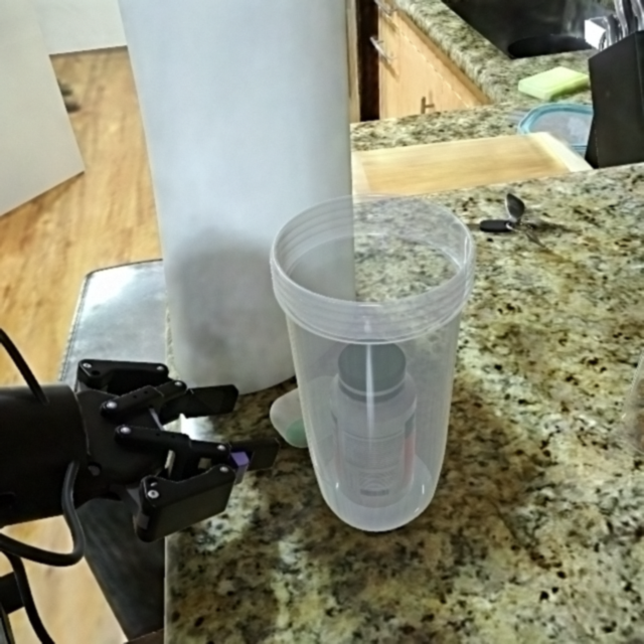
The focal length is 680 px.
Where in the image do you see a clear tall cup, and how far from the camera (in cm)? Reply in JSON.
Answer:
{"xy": [376, 430], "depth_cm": 34.3}

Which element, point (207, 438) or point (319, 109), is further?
point (207, 438)

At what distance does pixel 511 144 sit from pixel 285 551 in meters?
0.793

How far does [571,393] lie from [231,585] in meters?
0.275

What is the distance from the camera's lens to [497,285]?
23.75 inches

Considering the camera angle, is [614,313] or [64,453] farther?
[614,313]

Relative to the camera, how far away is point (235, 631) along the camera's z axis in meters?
0.376

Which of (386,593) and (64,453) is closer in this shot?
(64,453)

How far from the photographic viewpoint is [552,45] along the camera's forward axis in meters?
1.725

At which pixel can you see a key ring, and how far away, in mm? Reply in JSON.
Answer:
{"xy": [491, 225], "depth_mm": 667}

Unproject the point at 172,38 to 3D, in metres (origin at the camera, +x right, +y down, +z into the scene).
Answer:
(-0.085, -0.162, 0.387)

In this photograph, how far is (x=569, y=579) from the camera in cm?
38.7

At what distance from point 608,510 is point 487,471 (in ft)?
0.249

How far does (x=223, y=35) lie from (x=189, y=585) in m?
0.318

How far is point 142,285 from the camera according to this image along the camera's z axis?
46.26 inches

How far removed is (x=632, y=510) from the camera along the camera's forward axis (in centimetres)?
41.9

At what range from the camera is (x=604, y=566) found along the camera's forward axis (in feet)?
1.286

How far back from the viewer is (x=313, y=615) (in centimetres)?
38.0

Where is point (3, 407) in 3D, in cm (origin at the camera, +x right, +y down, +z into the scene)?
(-16.3, 4.4, 34.8)
